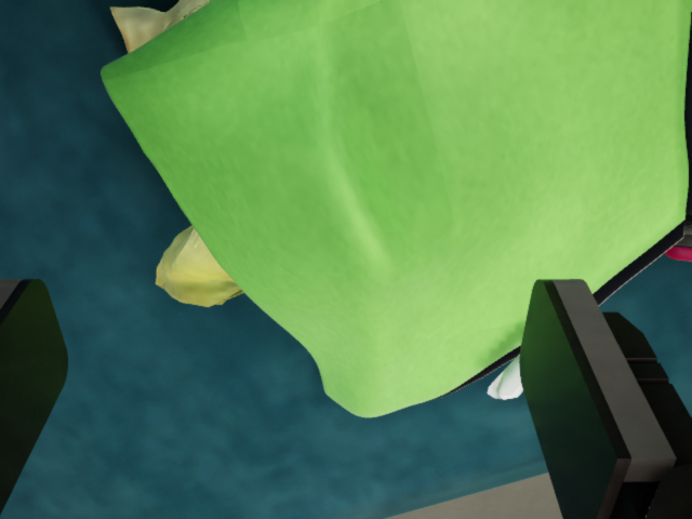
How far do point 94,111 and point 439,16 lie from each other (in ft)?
0.391

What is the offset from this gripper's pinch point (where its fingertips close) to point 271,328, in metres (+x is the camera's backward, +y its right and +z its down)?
(-0.146, -0.020, 0.019)

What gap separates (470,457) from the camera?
0.994ft

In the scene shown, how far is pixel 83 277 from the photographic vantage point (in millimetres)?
246

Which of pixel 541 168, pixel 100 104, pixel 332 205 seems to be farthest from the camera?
pixel 100 104

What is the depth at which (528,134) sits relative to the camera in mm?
165

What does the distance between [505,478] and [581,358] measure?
24.5 centimetres

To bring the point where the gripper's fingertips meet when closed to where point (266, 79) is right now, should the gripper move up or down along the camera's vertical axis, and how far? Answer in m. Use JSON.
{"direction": "up", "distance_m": 0.048}

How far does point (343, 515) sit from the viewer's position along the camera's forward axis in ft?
1.077

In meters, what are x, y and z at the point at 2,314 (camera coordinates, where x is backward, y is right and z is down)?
(-0.095, -0.049, 0.008)

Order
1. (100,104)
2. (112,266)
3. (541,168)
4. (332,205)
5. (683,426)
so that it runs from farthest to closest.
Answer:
(112,266) > (100,104) > (541,168) > (332,205) > (683,426)

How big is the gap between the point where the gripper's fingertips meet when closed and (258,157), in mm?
49

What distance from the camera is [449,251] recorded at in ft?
0.553

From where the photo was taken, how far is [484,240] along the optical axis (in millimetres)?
176

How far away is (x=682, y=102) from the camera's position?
175mm

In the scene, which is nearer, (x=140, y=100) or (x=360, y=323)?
(x=140, y=100)

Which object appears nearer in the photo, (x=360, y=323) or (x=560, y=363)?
(x=560, y=363)

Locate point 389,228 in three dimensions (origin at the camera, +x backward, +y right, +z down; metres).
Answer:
(-0.150, 0.010, -0.007)

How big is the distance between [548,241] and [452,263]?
3.1cm

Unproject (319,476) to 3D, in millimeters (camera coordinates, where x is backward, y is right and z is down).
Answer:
(-311, -12, 102)

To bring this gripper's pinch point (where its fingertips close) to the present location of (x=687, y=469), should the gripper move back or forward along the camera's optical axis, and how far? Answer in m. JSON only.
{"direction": "back", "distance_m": 0.042}

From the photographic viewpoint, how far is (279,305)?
0.193 m

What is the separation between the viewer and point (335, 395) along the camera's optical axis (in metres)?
0.262

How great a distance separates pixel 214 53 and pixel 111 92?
0.102 feet

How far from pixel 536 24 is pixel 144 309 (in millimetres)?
175

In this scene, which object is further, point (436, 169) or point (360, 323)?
point (360, 323)

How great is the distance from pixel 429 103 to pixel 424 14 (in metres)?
0.019
